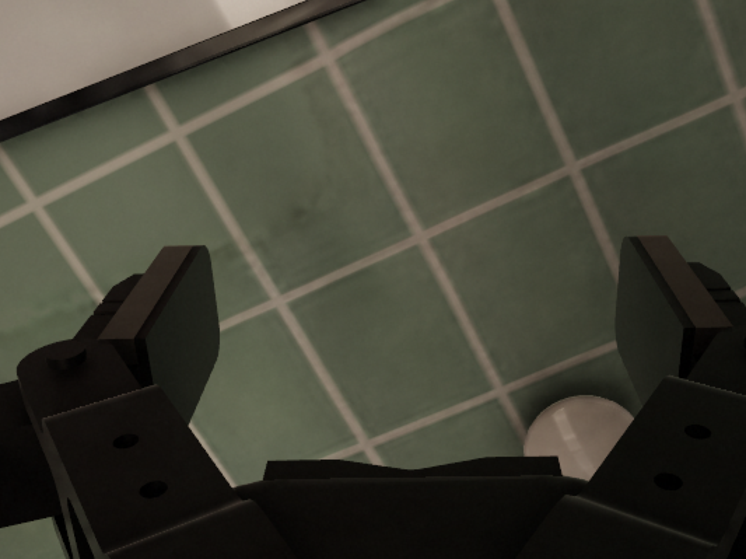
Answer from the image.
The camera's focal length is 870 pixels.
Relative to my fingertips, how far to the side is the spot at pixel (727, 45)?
right 6.7cm
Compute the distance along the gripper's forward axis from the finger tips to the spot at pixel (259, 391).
4.9cm
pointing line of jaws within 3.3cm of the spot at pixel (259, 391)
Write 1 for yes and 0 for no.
0
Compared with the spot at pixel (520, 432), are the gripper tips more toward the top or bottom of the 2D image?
top
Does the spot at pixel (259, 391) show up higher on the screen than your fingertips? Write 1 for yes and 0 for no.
0
